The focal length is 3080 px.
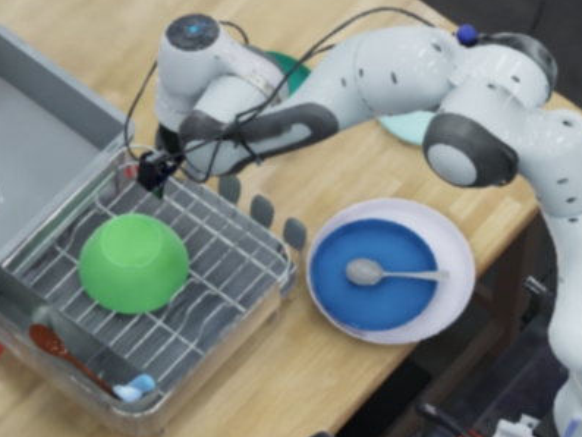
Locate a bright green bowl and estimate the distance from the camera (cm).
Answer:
[128,282], 433.8 cm

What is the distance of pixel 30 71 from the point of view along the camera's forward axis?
4546mm

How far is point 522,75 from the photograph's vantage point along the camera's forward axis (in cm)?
382.5

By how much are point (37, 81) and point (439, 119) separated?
0.945 metres

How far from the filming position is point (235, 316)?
14.425 feet

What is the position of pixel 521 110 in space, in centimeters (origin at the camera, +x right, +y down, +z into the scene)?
(28.5, -13.4, 381.0)

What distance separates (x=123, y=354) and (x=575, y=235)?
0.789 meters

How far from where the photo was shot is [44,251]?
4412 millimetres

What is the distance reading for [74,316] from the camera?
14.371ft

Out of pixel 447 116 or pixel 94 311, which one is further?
pixel 94 311

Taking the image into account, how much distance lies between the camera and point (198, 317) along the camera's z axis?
4.392 meters

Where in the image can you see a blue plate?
[403,244]

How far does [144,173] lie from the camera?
4.244 meters

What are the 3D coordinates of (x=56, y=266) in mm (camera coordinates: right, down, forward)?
(-337, 68, 4426)

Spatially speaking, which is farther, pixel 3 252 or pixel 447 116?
pixel 3 252

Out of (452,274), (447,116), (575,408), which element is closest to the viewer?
(447,116)

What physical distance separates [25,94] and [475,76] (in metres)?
1.009

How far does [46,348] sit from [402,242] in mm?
598

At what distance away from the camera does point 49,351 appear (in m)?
4.184

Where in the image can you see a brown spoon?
(40, 332)
